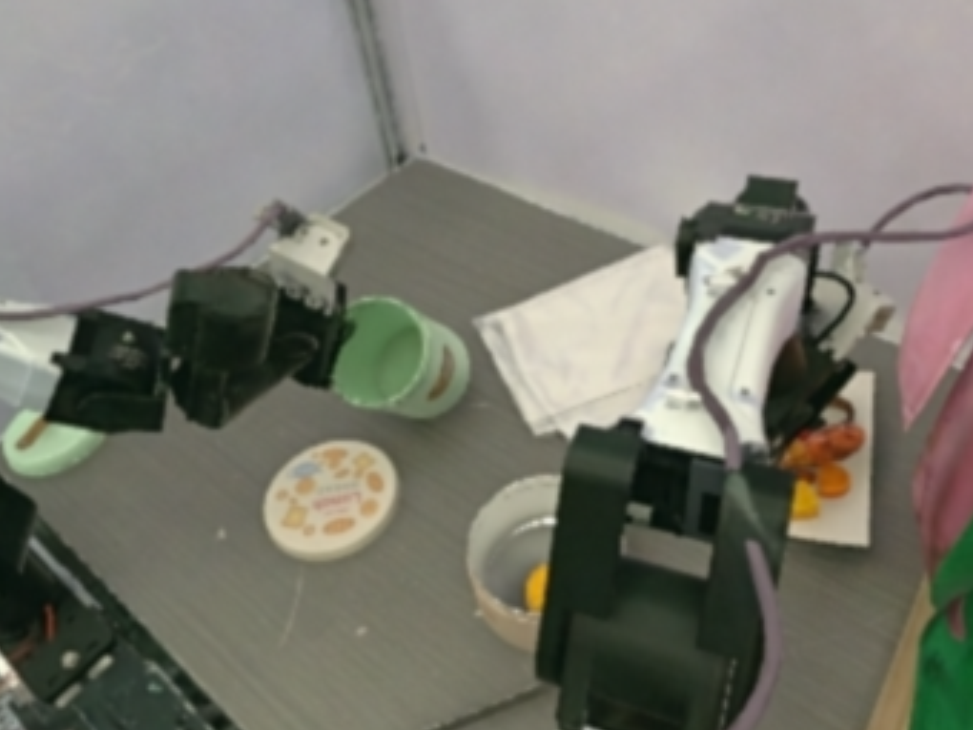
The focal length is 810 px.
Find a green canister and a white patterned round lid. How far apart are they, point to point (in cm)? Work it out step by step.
Green canister: pixel (370, 370), depth ~ 88.5 cm
White patterned round lid: pixel (336, 502), depth ~ 80.8 cm
Difference across the image ~ 12.7 cm
Depth difference = 88.5 - 80.8 = 7.7 cm
Distance = sqrt(difference across the image**2 + depth difference**2) = sqrt(12.7**2 + 7.7**2) = 14.9 cm
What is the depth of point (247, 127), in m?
1.115
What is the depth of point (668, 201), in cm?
105.2
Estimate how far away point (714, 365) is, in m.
0.381
